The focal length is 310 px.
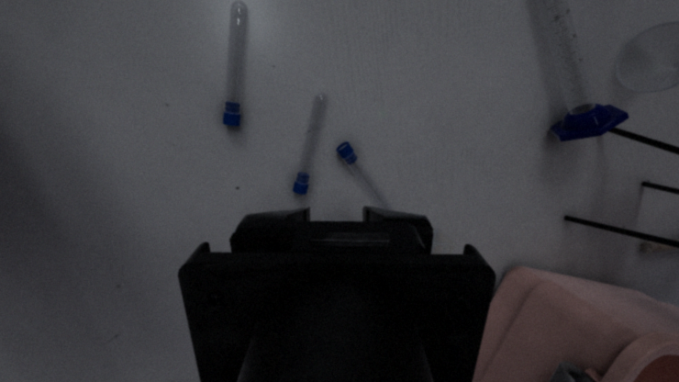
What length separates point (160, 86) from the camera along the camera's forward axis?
0.22 meters

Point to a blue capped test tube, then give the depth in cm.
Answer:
[233, 61], 21.6 cm

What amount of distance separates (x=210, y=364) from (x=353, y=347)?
0.07 metres

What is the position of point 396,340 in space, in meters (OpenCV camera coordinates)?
(0.015, 0.039, 0.080)

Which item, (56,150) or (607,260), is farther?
(607,260)

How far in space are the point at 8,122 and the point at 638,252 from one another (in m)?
0.68

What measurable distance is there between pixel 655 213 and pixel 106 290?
62.8cm

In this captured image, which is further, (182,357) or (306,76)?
(182,357)

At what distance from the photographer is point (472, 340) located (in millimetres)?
108

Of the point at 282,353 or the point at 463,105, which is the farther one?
the point at 463,105

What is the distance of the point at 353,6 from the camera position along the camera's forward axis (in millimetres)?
234

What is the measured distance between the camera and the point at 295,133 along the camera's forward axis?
0.26 m

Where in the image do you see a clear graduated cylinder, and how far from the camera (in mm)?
(567,45), 260 mm

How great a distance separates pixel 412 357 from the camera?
0.257 feet

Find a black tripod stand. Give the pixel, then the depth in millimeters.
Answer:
[606, 228], 321 millimeters

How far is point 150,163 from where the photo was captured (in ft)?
0.77

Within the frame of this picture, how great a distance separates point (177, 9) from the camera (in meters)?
0.21

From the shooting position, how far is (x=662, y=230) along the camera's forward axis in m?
0.41

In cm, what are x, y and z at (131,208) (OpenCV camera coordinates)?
(-16.6, 1.4, 24.3)

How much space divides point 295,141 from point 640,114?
14.92 inches

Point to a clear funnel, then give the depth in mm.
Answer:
[669,58], 305 mm
